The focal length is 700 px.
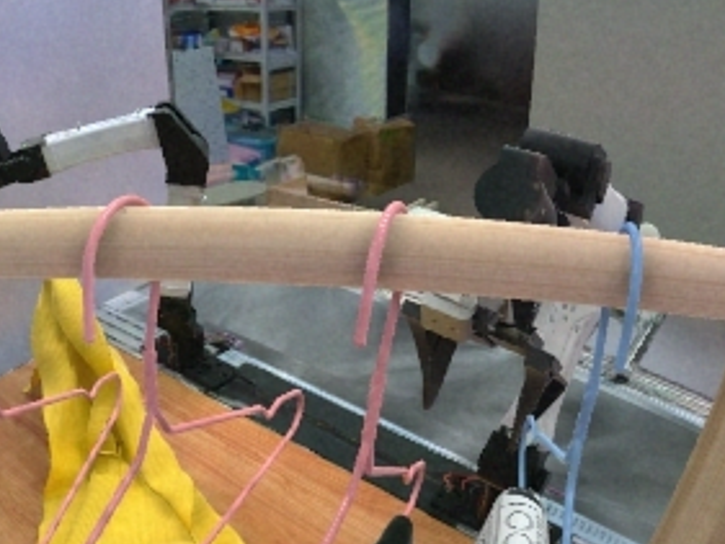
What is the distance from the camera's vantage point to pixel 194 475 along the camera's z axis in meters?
0.93

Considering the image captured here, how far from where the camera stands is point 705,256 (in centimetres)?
25.3

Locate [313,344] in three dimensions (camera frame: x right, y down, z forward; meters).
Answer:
(-0.090, 0.133, 1.278)

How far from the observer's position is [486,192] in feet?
1.79

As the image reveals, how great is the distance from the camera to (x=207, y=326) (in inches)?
51.85

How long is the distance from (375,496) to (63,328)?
0.49 meters

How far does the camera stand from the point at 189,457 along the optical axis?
3.178 feet

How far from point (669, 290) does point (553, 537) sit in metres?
0.71

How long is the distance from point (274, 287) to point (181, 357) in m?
0.37

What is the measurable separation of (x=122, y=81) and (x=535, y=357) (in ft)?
3.45

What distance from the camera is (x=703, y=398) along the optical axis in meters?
1.23

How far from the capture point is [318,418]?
1071mm

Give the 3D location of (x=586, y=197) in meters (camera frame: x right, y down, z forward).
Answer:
(0.196, -0.069, 0.589)

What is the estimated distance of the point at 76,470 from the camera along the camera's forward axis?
0.87 meters

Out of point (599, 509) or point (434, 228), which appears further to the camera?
point (599, 509)

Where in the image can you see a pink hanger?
(375, 393)

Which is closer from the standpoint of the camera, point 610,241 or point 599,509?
point 610,241
